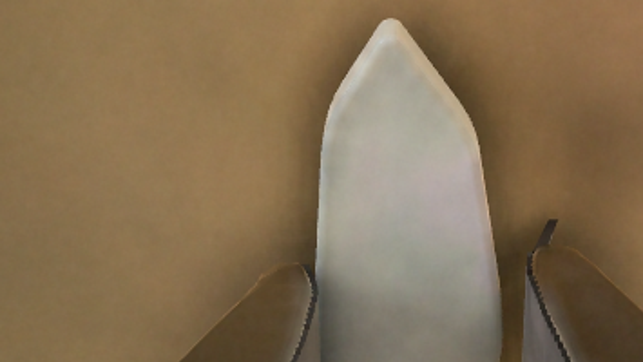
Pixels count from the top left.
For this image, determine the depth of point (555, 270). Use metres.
Approx. 0.089 metres
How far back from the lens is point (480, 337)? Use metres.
Approx. 0.099 metres
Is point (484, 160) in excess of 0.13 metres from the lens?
No
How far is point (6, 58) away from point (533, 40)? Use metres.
Approx. 0.041 metres
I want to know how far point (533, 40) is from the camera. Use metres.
Approx. 0.090 metres
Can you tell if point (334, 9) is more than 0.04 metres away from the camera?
Yes
